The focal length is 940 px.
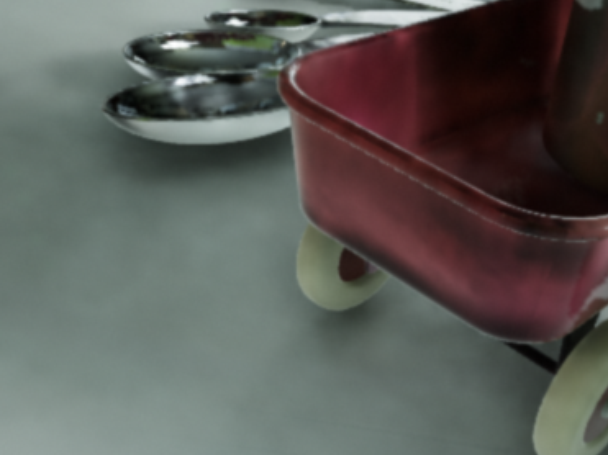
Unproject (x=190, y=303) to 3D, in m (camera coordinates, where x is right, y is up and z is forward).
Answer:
(-0.017, -0.012, 0.146)

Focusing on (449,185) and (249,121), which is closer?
(449,185)

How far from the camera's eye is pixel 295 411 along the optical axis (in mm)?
128

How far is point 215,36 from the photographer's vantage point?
0.709 ft

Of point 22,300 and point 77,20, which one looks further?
point 77,20

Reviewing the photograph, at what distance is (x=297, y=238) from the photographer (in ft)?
0.537

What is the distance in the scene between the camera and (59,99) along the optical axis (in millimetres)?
201

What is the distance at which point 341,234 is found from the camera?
11.5 cm

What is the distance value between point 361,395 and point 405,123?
0.039 metres

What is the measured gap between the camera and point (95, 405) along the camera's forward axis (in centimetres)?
12.7

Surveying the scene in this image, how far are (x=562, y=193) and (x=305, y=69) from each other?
4.2 cm

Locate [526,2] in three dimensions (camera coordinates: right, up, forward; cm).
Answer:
(3.5, 3.6, 14.7)

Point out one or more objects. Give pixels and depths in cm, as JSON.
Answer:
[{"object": "red toy wagon", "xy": [435, 141], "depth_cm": 14.1}, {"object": "silver measuring spoons", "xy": [230, 84], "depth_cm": 20.1}]

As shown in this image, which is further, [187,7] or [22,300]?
[187,7]

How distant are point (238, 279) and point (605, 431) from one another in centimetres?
6.2

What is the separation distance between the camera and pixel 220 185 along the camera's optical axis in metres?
0.177

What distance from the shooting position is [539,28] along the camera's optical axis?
0.497ft

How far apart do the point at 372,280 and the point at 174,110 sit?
0.219ft
